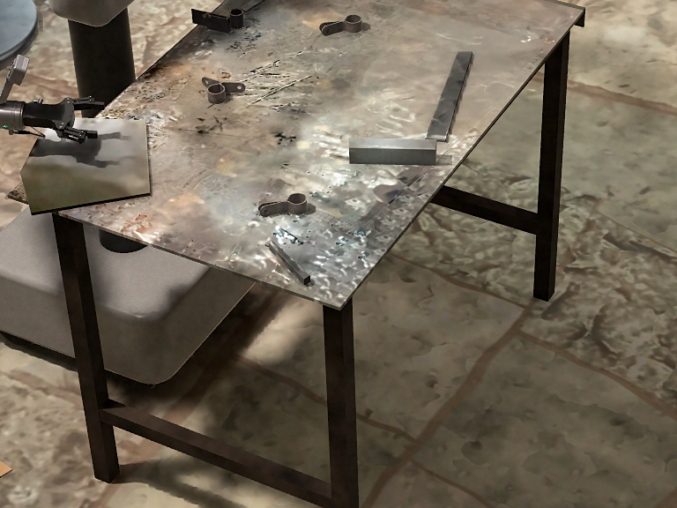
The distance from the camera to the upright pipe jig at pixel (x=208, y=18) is 13 ft.
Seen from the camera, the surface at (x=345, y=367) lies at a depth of 11 ft.
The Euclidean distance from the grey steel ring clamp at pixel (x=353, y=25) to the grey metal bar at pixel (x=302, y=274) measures 3 ft.
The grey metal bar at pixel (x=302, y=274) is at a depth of 11 ft.
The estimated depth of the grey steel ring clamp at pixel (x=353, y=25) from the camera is 13 ft.
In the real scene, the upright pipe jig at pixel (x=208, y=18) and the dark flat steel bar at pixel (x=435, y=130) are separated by 2 ft, point to point.
